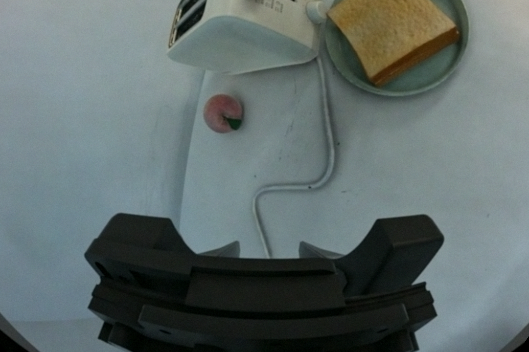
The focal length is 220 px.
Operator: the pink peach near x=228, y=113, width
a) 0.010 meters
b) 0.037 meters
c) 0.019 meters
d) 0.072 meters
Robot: d)
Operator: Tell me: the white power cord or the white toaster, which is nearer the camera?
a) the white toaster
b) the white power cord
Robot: a)
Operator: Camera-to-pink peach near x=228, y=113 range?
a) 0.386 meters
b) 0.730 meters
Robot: a)
